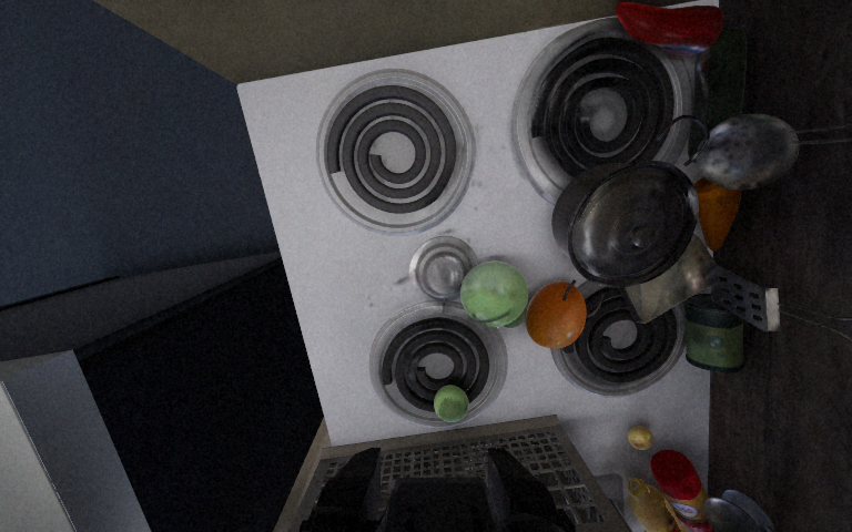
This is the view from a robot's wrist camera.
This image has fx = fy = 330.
Seen from my wrist camera, is the slotted spatula at pixel (764, 299) above or below my line, and how far? up by 8.1 cm
Report the depth value at the orange toy vegetable at pixel (569, 321). 25.0 cm
How far is the orange toy vegetable at pixel (569, 321) laterally from where the fingertips are? right by 10.5 cm
How far does the spot at pixel (640, 438) sit from the gripper fingertips? 25.6 cm
How far ahead, along the approach direction, is the slotted spatula at pixel (764, 299) from the gripper fingers? 5.6 cm
Is the silver skimmer ladle at pixel (754, 162) on the left or right of the gripper as seen in the photo? right
If the gripper moves 10 cm in the direction it points, is it still short of the metal pot at pixel (569, 197), or not? Answer yes or no. no
Along the tool's pointing axis, how far past the tip is the silver skimmer ladle at pixel (754, 162)? 5.0 cm
